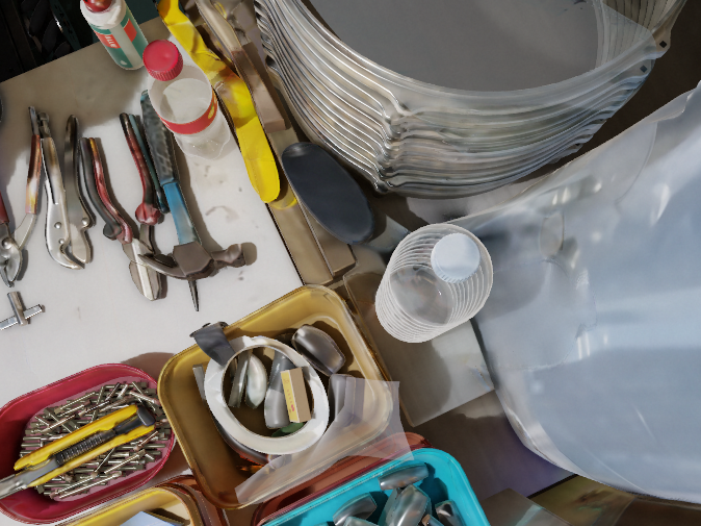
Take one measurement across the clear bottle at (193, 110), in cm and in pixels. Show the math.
Actual span ≈ 5.7 cm
Edge pixels: (164, 124), (217, 99)
Apparent span = √((217 - 164)² + (124 - 99)²) = 59 px
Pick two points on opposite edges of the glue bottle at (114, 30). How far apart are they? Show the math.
Actual span ≈ 4.2 cm
Edge pixels: (100, 40), (134, 18)
Apparent span = √((134 - 100)² + (40 - 18)²) = 40 px
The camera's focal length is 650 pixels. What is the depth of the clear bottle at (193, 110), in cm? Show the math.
Distance from the camera = focal length × actual span / apparent span = 650 × 5.7 / 59 = 62.8 cm
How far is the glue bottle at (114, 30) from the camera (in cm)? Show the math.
Distance from the camera = focal length × actual span / apparent span = 650 × 4.2 / 40 = 68.2 cm
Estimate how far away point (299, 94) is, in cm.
62.6
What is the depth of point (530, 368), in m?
0.57
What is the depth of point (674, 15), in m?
0.50
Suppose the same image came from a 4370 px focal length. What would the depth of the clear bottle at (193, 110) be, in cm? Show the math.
Distance from the camera = focal length × actual span / apparent span = 4370 × 5.7 / 59 = 422.2 cm
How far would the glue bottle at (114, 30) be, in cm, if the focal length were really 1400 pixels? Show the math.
Distance from the camera = focal length × actual span / apparent span = 1400 × 4.2 / 40 = 147.0 cm
